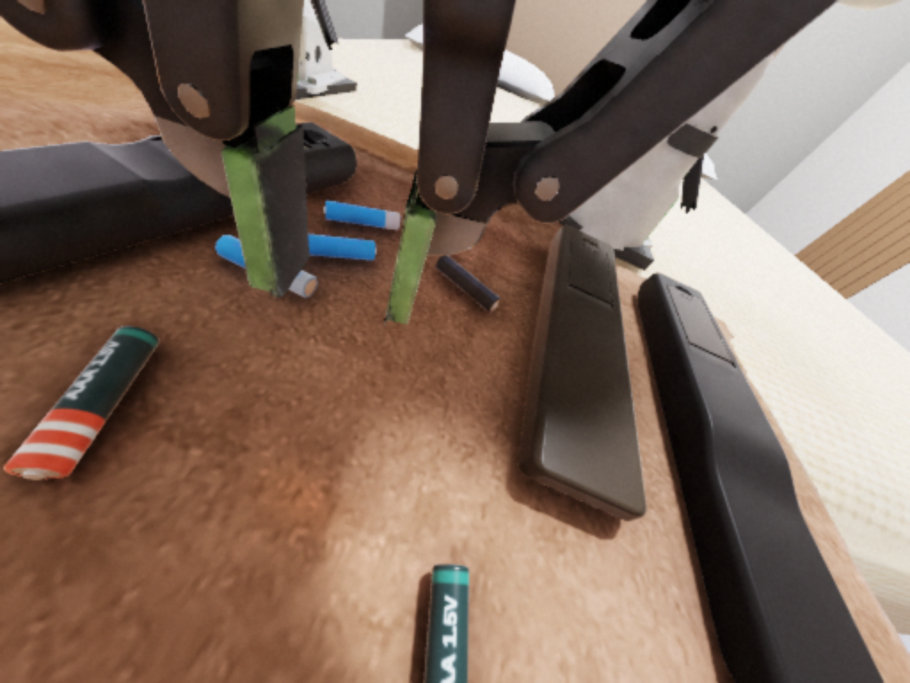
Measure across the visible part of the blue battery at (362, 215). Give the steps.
Physical span: about 4.4 cm
Endpoints: (323, 209), (399, 222)
Span in pixels = sqrt((399 - 323)^2 + (222 - 209)^2) = 77 px
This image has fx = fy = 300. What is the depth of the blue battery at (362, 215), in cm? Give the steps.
Distance = focal length * physical span / span in pixels = 300 * 4.4 / 77 = 17.1 cm
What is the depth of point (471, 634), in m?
0.08
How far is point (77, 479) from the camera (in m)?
0.08
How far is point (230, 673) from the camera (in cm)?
6.4
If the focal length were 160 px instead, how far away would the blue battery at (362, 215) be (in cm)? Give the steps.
Distance = focal length * physical span / span in pixels = 160 * 4.4 / 77 = 9.1 cm
